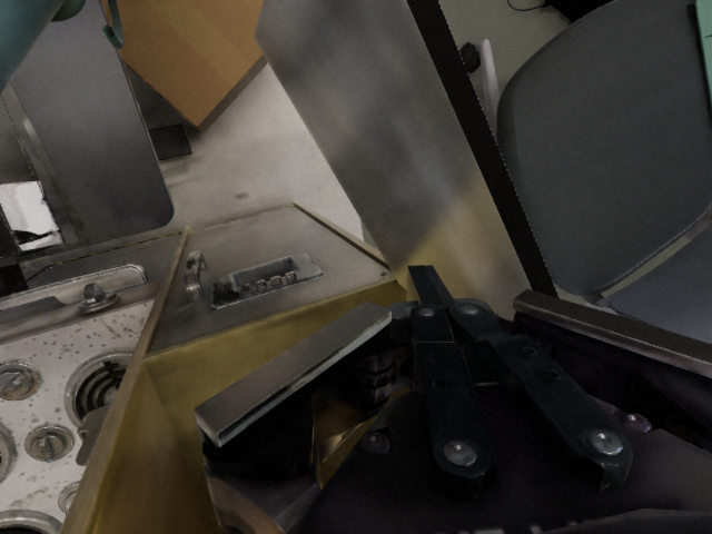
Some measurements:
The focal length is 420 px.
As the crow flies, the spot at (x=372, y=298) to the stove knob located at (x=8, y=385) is seventeen inches.
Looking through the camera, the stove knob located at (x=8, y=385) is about nineteen inches away.
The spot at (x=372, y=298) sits seventeen inches from the camera.
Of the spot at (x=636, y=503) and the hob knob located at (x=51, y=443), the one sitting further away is the hob knob located at (x=51, y=443).
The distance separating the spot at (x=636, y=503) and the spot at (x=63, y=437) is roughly twenty-six inches.
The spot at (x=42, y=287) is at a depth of twenty-four inches.
